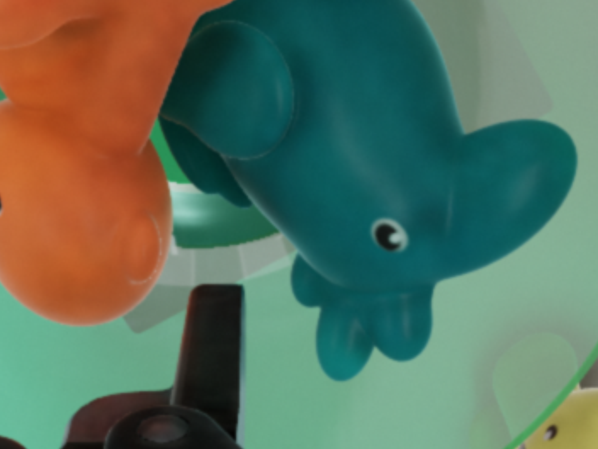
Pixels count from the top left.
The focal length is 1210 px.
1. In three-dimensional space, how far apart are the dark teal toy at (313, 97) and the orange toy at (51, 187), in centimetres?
4.7 centimetres
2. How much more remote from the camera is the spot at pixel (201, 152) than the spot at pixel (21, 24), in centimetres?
4.8 centimetres
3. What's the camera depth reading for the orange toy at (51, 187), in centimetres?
20.7 centimetres
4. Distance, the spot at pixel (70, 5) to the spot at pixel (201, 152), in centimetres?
5.0 centimetres
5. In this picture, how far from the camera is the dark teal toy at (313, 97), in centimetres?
20.7 centimetres
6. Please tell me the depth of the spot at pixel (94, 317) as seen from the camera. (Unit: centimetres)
21.8 centimetres
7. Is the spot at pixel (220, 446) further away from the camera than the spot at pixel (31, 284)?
no
